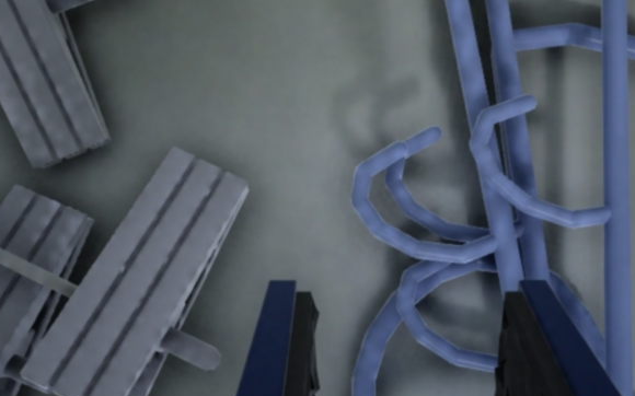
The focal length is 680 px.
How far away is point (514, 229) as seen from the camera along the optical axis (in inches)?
5.74

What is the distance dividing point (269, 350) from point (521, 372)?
0.097ft

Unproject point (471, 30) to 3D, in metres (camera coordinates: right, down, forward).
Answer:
(0.035, -0.038, 0.152)

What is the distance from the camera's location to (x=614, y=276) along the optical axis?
138 millimetres

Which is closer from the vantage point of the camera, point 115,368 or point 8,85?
point 115,368

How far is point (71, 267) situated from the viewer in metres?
0.16

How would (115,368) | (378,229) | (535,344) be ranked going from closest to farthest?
(535,344) < (115,368) < (378,229)

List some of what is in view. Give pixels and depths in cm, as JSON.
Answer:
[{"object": "light grey clip assembly", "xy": [107, 361], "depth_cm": 12.6}, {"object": "blue hanger", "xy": [390, 317], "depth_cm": 15.8}]

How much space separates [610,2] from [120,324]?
123mm

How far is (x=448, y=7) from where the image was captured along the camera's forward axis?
154 millimetres

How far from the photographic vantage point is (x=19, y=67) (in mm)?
157

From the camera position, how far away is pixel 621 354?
136mm

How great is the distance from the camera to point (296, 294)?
0.09 metres

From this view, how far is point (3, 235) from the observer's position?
0.15 meters

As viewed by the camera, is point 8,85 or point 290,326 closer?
point 290,326

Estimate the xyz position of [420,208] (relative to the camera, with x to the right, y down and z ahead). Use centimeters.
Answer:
(2.3, 0.2, 15.2)
